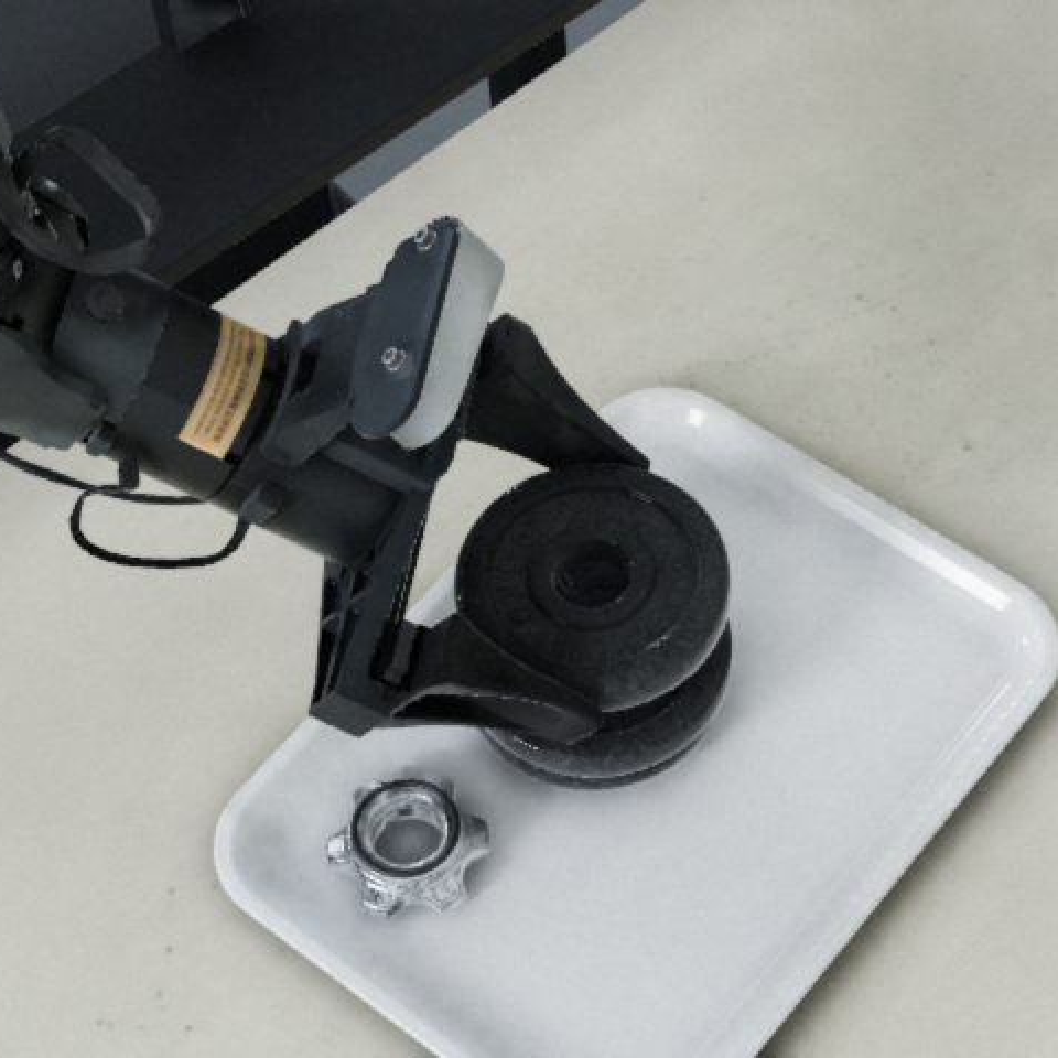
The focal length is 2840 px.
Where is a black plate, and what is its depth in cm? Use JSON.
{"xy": [565, 505], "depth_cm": 96.2}
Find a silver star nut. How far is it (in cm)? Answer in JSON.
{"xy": [404, 799], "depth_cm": 96.3}
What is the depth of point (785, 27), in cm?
117.4
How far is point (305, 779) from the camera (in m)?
0.984
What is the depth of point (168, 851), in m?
0.979
